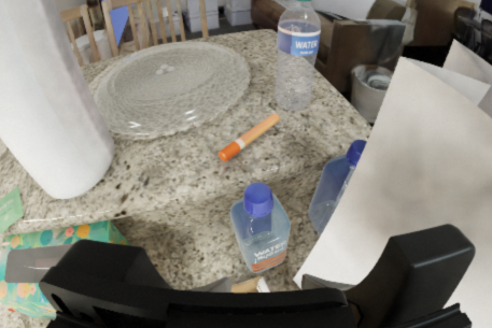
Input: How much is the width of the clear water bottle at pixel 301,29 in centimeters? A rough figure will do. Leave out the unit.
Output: 6
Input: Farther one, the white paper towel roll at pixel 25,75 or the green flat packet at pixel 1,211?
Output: green flat packet
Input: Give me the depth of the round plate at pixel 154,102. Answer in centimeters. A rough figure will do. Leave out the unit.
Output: 40
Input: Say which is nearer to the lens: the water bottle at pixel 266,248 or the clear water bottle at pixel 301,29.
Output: water bottle
